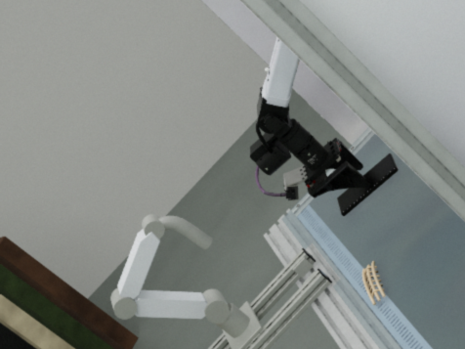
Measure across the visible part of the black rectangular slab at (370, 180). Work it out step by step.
True size ≈ 15.8 cm
Opposite edges: (339, 208), (394, 161)
Apparent size = sqrt((394 - 339)^2 + (208 - 161)^2) = 72 px
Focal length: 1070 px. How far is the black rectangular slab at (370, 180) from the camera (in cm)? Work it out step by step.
Distance from the camera = focal length * true size / apparent size = 1070 * 15.8 / 72 = 234.8 cm
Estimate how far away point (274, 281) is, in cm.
228.6
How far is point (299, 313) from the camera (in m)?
2.171
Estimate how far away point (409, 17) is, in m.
1.145
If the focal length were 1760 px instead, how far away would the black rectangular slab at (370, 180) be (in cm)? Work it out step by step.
Distance from the camera = focal length * true size / apparent size = 1760 * 15.8 / 72 = 386.2 cm
